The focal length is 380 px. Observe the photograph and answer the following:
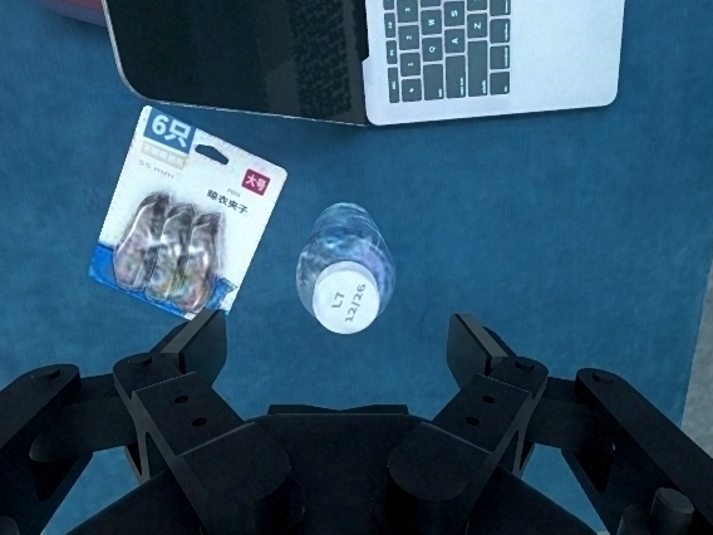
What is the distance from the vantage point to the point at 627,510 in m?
0.066

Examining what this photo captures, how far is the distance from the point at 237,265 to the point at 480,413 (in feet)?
1.014

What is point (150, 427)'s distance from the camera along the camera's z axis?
0.233ft

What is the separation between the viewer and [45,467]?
0.088m

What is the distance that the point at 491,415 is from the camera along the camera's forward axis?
0.072m

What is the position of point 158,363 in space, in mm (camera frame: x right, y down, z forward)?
(-50, 25, 97)

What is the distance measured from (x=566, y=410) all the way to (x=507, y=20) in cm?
31.5

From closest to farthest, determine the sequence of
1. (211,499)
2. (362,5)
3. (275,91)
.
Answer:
(211,499), (275,91), (362,5)

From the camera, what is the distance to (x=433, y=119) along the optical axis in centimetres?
31.4

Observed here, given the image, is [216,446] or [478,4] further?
[478,4]

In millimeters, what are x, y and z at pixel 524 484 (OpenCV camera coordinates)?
(29, 38, 64)

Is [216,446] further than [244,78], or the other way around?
[244,78]

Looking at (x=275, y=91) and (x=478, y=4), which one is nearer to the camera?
(x=275, y=91)

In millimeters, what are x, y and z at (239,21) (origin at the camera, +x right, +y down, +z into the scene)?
(-58, -121, 190)

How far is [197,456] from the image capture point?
0.057m

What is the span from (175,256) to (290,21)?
0.210m

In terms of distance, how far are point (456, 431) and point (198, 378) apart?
5.4 cm

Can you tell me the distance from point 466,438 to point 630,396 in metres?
0.052

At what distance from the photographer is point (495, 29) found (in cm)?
29.9

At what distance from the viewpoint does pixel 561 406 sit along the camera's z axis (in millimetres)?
95

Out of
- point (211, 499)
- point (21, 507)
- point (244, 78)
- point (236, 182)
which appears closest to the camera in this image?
point (211, 499)

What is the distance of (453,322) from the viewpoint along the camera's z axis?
141mm

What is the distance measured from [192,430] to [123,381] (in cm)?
3.4
